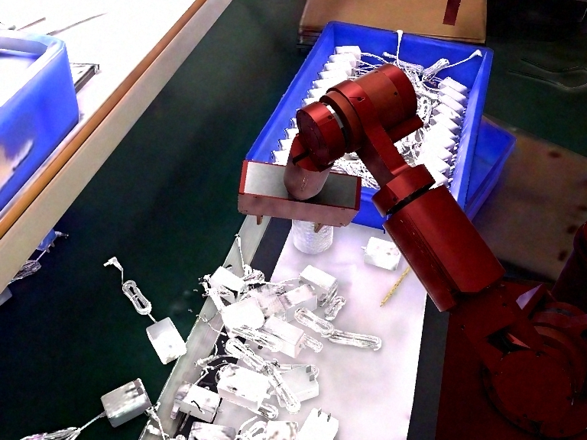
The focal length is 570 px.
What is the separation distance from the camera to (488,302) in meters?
0.477

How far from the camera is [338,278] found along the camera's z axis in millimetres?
870

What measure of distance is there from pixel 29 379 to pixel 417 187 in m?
0.585

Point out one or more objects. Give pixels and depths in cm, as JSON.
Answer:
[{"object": "white power adapter", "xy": [163, 332], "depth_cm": 77.4}]

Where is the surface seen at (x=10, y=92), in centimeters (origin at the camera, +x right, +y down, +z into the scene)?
(-18.5, -8.4, 37.1)

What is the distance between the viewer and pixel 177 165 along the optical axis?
1.056 m

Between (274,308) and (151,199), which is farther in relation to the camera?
(151,199)

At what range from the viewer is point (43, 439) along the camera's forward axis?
2.263ft

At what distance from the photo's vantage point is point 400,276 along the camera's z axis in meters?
0.864

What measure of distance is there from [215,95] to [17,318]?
61.4cm

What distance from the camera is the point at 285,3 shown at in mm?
1510

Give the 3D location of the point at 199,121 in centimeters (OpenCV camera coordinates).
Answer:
(-19.0, -19.9, 114.9)

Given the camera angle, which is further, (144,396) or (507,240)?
(507,240)

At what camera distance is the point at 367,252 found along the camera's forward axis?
87.1 cm

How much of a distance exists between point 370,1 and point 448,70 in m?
0.314

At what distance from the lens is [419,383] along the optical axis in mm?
753

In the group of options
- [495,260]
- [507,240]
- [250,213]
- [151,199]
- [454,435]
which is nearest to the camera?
[495,260]

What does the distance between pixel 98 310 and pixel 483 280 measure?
0.580 metres
